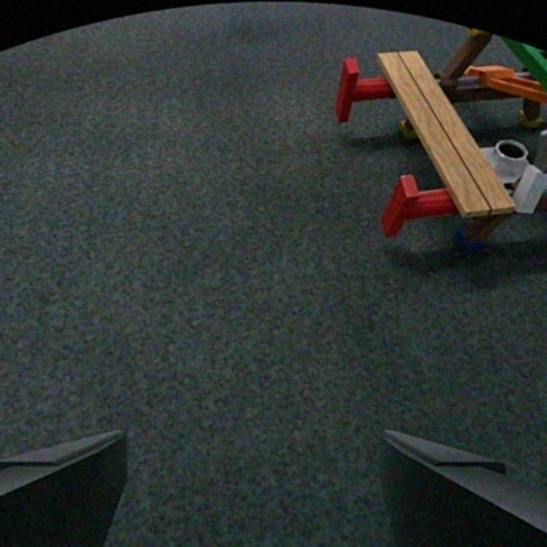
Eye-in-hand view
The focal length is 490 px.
Seen from the wrist camera, the bench at x=433, y=122 sits off the gripper axis vertically, at 12.5 centimeters up.
Looking through the camera, the red t-shaped bar at x=371, y=90 is about 36.0 centimeters away.
The bench at x=433, y=122 lies to the gripper's right.
In this image, point x=309, y=343 sits on the gripper's right.
For pointing at the red t-shaped bar at x=371, y=90, the required shift in the wrist image is up.
Straight-line range from the fingertips to point x=43, y=305: 24.0 centimeters.
Reaching point x=440, y=181 means the fingers travel 13.1 centimeters right, 9.4 centimeters up and 28.0 centimeters forward.
The lateral offset of the red t-shaped bar at x=371, y=90 from the gripper fingertips is 7.6 centimeters right.
